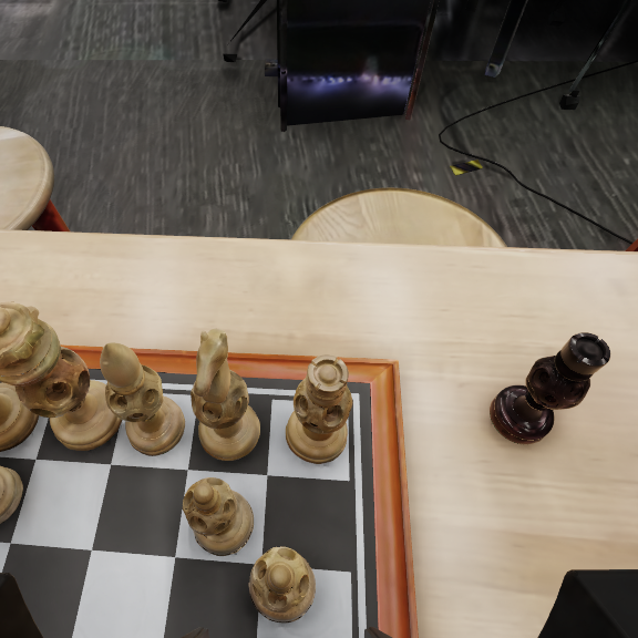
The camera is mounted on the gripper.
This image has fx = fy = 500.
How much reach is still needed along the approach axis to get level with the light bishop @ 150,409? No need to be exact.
0.08 meters
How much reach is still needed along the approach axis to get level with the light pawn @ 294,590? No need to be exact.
0.03 meters
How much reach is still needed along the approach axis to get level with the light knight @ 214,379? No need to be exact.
0.07 meters
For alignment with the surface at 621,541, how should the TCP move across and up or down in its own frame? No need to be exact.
right by 0.16 meters, down by 0.05 meters
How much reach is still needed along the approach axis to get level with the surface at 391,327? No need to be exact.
0.19 meters
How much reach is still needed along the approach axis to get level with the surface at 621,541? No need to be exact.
0.09 meters
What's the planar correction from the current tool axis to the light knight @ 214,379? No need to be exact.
left by 0.03 meters, up by 0.05 meters
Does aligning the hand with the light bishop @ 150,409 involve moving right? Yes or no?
no
